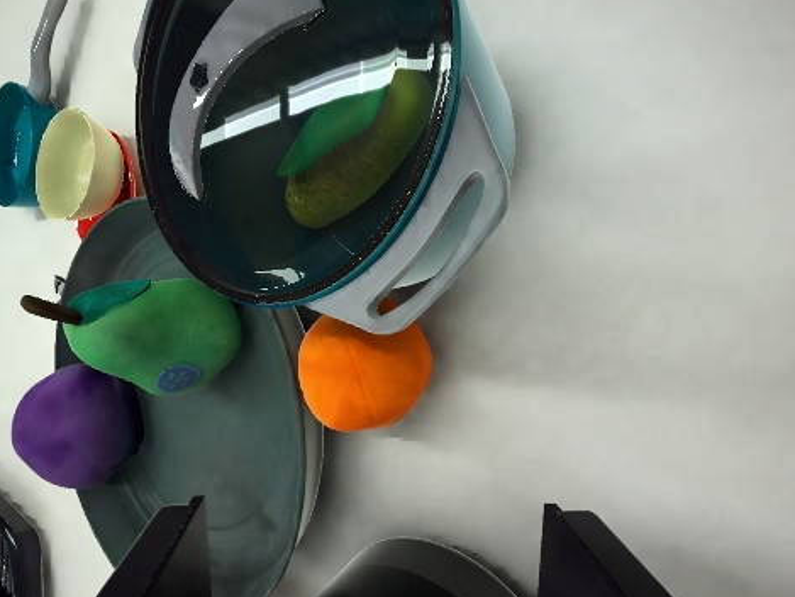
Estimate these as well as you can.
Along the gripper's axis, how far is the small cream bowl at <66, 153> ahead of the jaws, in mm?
257 millimetres.

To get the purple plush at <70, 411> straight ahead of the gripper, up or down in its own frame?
Down.

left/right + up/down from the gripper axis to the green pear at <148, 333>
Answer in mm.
Left 96 millimetres / up 10 millimetres.

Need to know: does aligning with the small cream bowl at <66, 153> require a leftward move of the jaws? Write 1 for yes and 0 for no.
1

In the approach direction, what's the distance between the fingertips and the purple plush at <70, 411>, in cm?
18.1 centimetres.

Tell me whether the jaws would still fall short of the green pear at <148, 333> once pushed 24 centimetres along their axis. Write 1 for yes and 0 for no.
0

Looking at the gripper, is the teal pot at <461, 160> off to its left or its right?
Right.

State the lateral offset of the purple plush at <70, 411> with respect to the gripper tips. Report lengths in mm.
Left 184 millimetres.

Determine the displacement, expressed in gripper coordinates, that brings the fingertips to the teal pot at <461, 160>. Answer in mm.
Right 19 millimetres / up 68 millimetres / forward 23 millimetres.

